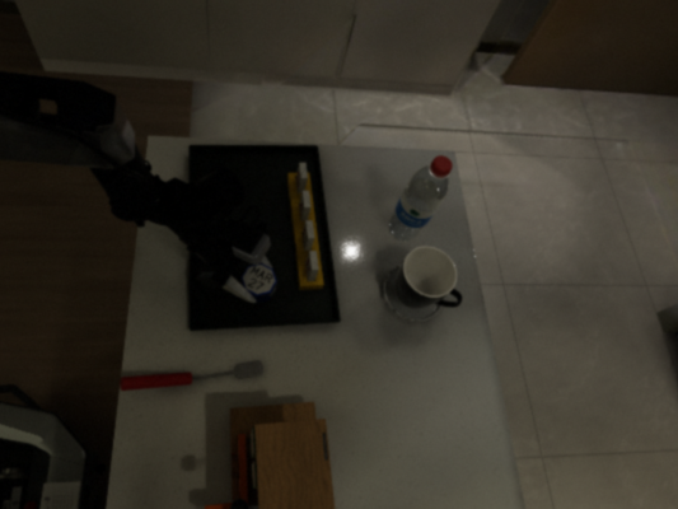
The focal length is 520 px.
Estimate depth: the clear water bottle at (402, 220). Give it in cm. 89.3 centimetres.
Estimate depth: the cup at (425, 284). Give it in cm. 91.2 centimetres.
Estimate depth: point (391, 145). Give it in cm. 214.1 centimetres.
